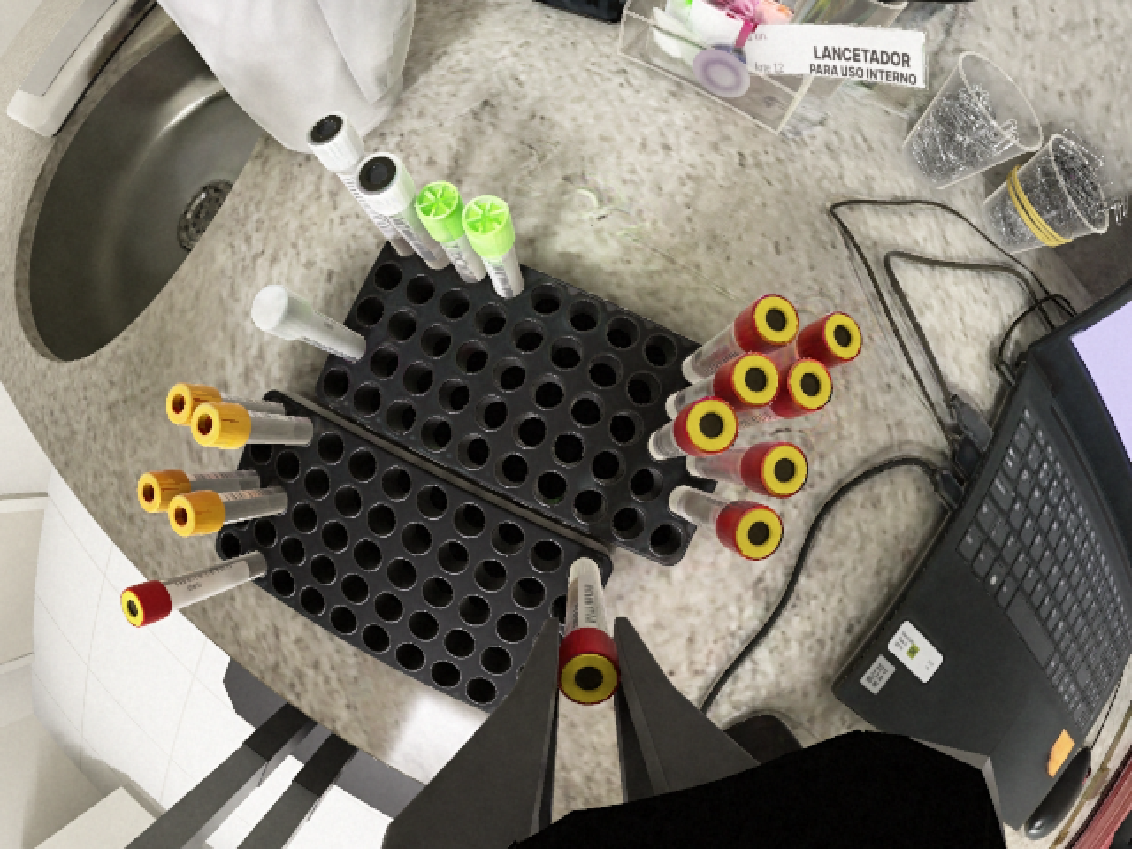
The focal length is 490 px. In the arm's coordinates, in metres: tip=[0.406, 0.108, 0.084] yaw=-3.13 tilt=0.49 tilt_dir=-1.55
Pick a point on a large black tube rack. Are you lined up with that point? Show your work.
Large black tube rack: pixel (497, 368)
Spot straight below the gripper: (582, 597)
Error right in the image ~ -0.036 m
Error up in the image ~ 0.083 m
Image right, in the arm's axes = (cos(yaw), sin(yaw)) = (cos(-3.13), sin(-3.13)) = (-1.000, -0.012)
Image up, in the arm's axes = (-sin(yaw), cos(yaw)) = (0.012, -1.000)
Move = error right * image right + error up * image up = -0.036 * (-1.000, -0.012) + 0.083 * (0.012, -1.000) = (0.037, -0.083) m
Target = tip + move = (0.406, 0.108) + (0.037, -0.083) = (0.443, 0.025) m
Distance to move = sqrt(0.037**2 + (-0.083)**2) = 0.091 m
Lined up (within 0.02 m)? 0.091 >= 0.02, so no
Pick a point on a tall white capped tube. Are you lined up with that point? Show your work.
Tall white capped tube: pixel (374, 175)
Spot straight below the gripper: (582, 597)
Error right in the image ~ -0.064 m
Error up in the image ~ 0.129 m
Image right, in the arm's axes = (cos(yaw), sin(yaw)) = (cos(-3.13), sin(-3.13)) = (-1.000, -0.012)
Image up, in the arm's axes = (-sin(yaw), cos(yaw)) = (0.012, -1.000)
Move = error right * image right + error up * image up = -0.064 * (-1.000, -0.012) + 0.129 * (0.012, -1.000) = (0.066, -0.128) m
Target = tip + move = (0.406, 0.108) + (0.066, -0.128) = (0.472, -0.020) m
Distance to move = sqrt(0.066**2 + (-0.128)**2) = 0.144 m
Lined up (within 0.02 m)? 0.144 >= 0.02, so no
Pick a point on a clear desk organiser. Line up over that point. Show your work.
Clear desk organiser: pixel (757, 87)
Spot straight below the gripper: (582, 597)
Error right in the image ~ 0.097 m
Error up in the image ~ 0.242 m
Image right, in the arm's axes = (cos(yaw), sin(yaw)) = (cos(-3.13), sin(-3.13)) = (-1.000, -0.012)
Image up, in the arm's axes = (-sin(yaw), cos(yaw)) = (0.012, -1.000)
Move = error right * image right + error up * image up = 0.097 * (-1.000, -0.012) + 0.242 * (0.012, -1.000) = (-0.094, -0.243) m
Target = tip + move = (0.406, 0.108) + (-0.094, -0.243) = (0.312, -0.135) m
Distance to move = sqrt((-0.094)**2 + (-0.243)**2) = 0.261 m
Already lined up (within 0.02 m)? 0.261 >= 0.02, so no
